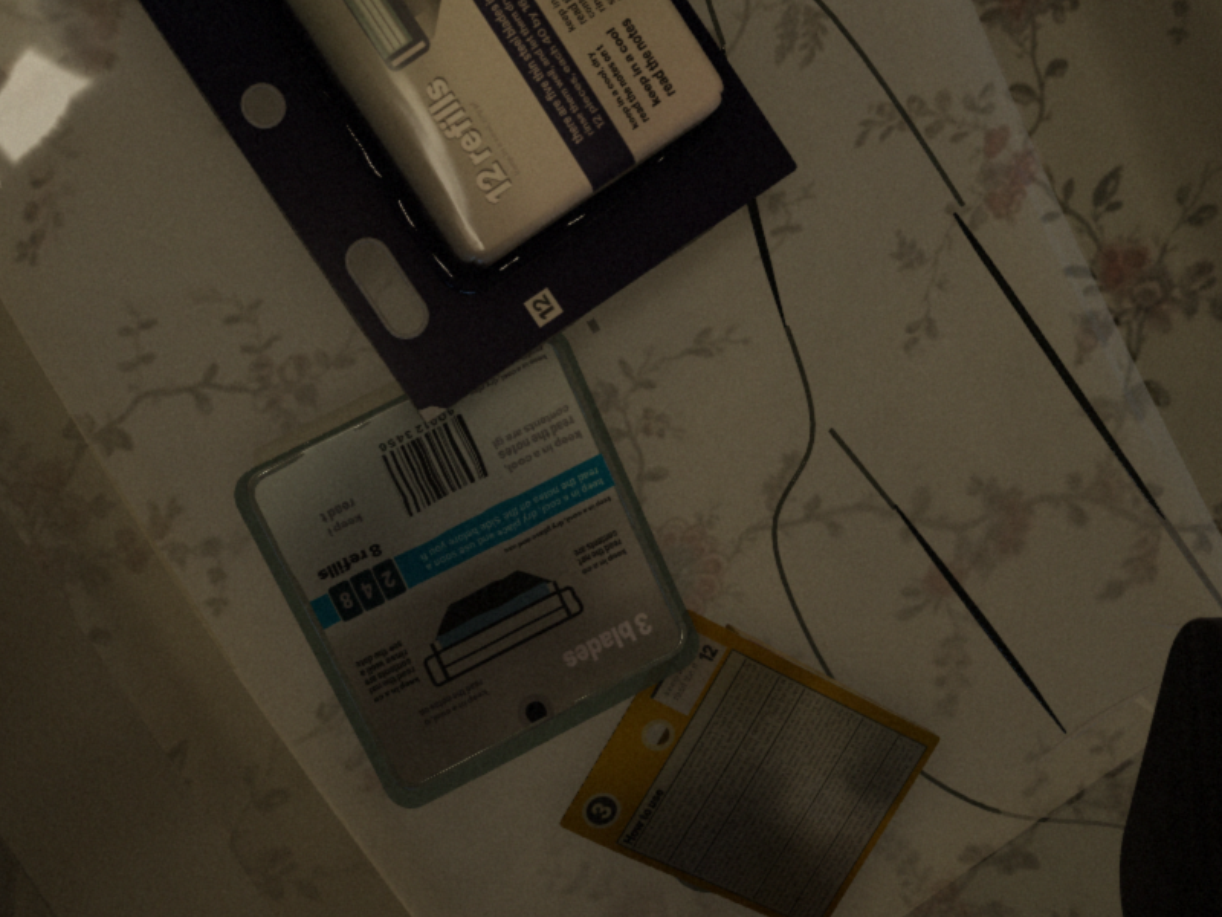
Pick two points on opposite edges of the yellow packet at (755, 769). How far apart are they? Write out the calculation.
Real size: about 7.9 cm
Opposite edges: (695, 884), (810, 666)
Size in the image = sqrt((810 - 695)^2 + (884 - 666)^2) = 246 px
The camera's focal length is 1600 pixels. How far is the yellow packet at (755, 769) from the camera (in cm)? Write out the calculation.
Depth = focal length * real size / size in the image = 1600 * 7.9 / 246 = 51.4 cm
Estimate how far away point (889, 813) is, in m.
0.529
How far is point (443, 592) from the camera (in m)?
0.454
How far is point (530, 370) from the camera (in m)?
0.445
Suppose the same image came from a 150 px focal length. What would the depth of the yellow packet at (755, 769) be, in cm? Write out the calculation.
Depth = focal length * real size / size in the image = 150 * 7.9 / 246 = 4.8 cm
